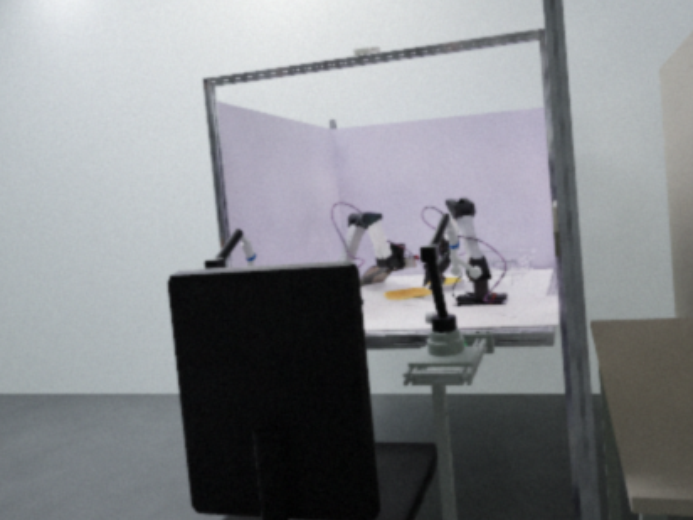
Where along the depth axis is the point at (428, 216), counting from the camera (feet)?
about 9.4 feet
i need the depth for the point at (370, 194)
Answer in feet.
about 9.8 feet
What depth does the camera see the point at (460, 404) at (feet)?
about 9.8 feet
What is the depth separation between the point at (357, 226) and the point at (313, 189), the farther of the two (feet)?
about 1.6 feet
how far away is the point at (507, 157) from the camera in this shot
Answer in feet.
about 8.7 feet
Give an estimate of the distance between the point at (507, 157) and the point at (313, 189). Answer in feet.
about 3.4 feet
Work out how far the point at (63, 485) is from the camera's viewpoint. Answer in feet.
about 9.3 feet
